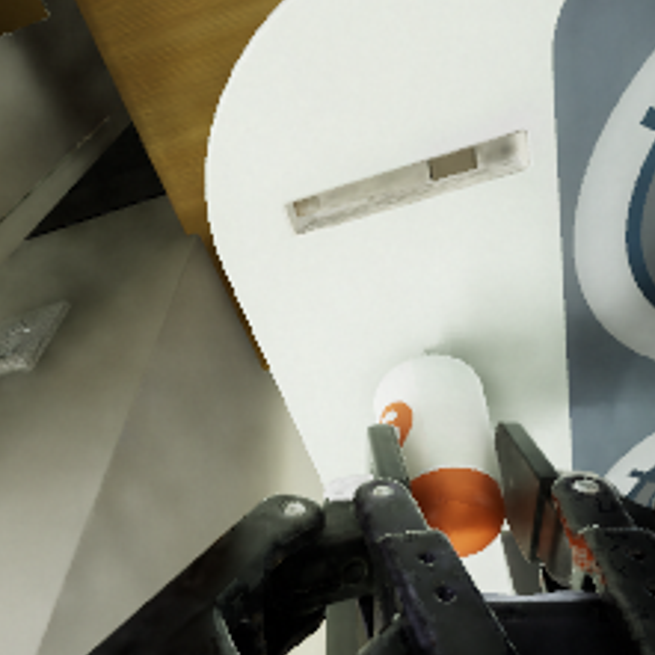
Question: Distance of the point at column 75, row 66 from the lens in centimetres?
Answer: around 79.6cm

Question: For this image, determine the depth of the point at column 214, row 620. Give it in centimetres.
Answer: around 8.2cm

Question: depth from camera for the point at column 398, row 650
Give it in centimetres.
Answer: around 7.8cm

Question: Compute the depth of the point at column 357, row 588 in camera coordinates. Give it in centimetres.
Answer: around 11.7cm

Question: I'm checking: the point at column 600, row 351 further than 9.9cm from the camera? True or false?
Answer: true

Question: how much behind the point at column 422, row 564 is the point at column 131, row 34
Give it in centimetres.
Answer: around 53.7cm

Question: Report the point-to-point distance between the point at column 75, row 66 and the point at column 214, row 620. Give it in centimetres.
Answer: around 84.4cm

